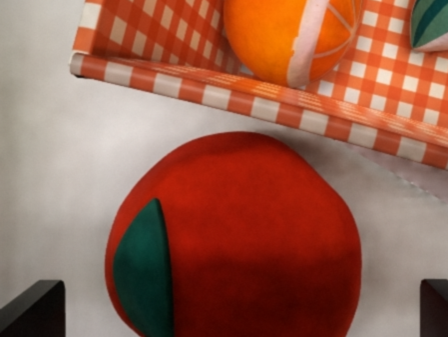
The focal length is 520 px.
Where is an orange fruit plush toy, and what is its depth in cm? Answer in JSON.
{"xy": [266, 12], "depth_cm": 15.3}
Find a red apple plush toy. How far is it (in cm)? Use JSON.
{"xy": [192, 262], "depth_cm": 13.0}
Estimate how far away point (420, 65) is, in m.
0.206
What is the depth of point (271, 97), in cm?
11.2
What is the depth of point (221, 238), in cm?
13.2
